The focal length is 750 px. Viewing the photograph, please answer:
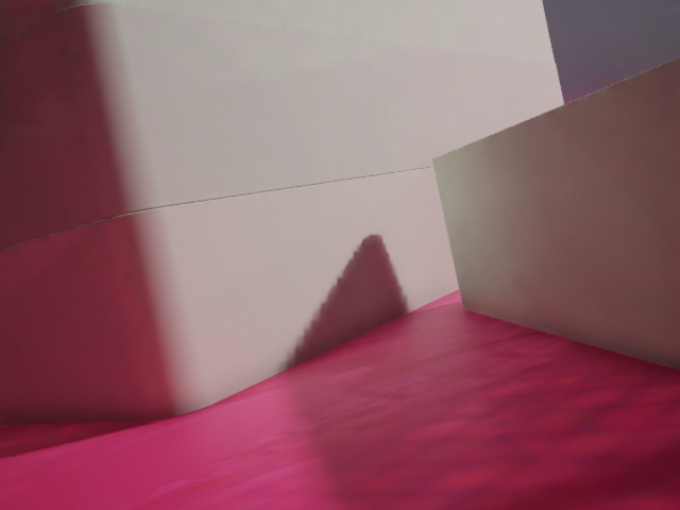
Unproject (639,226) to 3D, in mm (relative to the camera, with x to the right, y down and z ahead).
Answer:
(54, -5, 135)

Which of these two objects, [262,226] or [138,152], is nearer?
[138,152]

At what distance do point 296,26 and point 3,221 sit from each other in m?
0.11

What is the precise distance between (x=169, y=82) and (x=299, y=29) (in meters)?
0.07

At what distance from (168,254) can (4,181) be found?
57mm

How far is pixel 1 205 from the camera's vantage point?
209mm

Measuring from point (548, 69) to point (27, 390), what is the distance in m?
0.35

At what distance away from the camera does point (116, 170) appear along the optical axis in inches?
7.20

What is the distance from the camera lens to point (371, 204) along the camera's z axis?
0.867ft

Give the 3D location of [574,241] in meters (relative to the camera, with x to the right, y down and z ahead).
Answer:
(0.051, -0.003, 0.162)

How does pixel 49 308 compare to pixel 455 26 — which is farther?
pixel 455 26

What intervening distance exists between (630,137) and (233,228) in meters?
0.11

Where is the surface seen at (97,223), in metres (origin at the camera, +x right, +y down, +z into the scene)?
(-0.060, -0.008, 0.186)

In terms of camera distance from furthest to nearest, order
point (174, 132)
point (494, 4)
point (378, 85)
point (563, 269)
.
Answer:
point (494, 4)
point (378, 85)
point (174, 132)
point (563, 269)

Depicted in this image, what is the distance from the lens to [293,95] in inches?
9.38

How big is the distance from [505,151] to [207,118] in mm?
81

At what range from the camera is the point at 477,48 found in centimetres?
36.4

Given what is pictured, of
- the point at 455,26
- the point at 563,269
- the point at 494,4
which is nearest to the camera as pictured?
the point at 563,269

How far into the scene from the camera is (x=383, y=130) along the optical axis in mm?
279

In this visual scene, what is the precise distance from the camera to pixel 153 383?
0.18 metres

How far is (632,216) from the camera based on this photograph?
0.14 metres

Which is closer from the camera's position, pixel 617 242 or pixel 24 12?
pixel 617 242

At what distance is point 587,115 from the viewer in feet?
0.47
